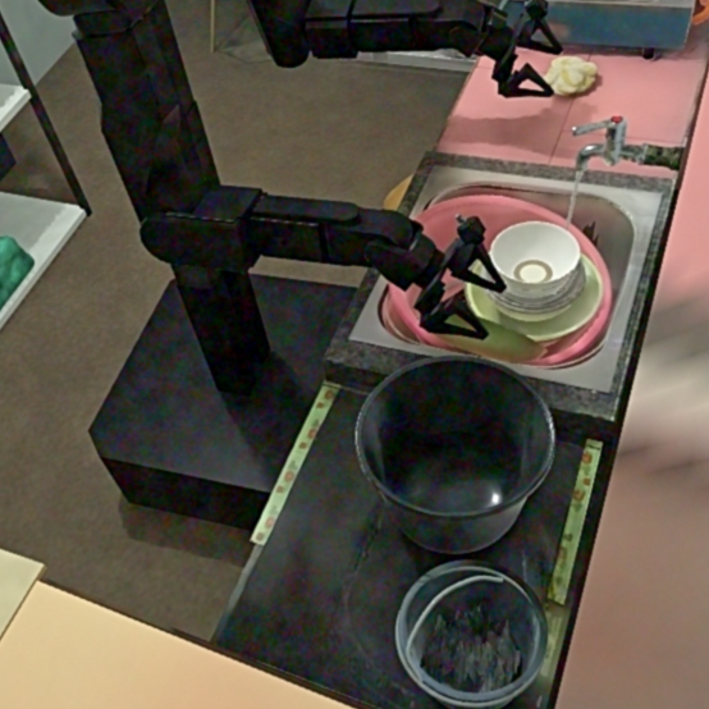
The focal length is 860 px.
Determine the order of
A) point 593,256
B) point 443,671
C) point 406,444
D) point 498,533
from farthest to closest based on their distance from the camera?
point 593,256 → point 406,444 → point 498,533 → point 443,671

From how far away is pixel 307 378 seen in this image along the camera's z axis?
77.42 inches

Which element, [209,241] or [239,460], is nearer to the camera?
[209,241]

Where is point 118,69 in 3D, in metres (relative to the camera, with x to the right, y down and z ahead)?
(-0.294, -0.354, 1.077)

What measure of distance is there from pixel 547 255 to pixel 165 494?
3.419 ft

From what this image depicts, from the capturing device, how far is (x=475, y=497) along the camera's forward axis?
1.141 meters

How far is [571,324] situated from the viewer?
1.371 metres

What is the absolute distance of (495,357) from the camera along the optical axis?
127.6cm

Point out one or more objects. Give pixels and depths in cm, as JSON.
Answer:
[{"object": "white bowl", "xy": [544, 251], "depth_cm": 139.2}, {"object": "black container", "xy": [458, 486], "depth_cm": 115.4}, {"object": "yellowish white dish cloth", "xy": [581, 73], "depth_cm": 161.1}, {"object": "silver tap", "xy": [608, 156], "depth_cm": 120.6}]

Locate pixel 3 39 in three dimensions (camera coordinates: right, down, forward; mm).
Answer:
(-947, -849, 2324)

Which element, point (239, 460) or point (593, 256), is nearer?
point (593, 256)

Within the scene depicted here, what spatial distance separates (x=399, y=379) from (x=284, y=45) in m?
0.761

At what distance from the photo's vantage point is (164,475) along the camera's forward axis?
186.3 cm

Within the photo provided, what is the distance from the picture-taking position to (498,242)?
137.3cm

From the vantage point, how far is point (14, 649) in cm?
95.5

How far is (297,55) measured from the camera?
155.8 cm

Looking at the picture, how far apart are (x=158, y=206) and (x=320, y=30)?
49.7 centimetres

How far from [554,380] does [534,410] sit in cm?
15.9
